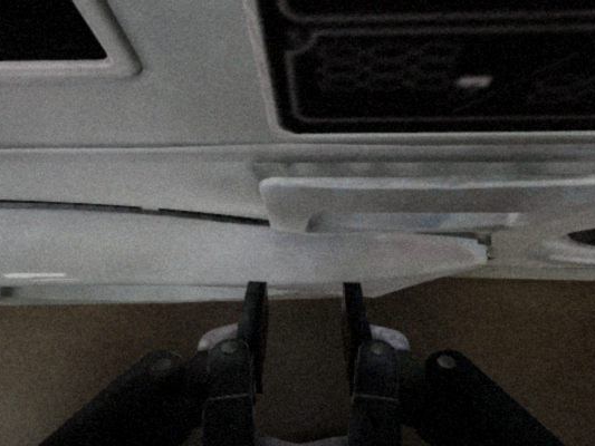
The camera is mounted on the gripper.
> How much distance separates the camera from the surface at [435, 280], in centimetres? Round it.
100cm
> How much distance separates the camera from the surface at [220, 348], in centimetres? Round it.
13cm
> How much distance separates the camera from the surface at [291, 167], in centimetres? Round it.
18cm
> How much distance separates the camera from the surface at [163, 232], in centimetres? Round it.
25cm
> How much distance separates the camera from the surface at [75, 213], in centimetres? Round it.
24cm
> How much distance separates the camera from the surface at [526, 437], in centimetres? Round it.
10cm
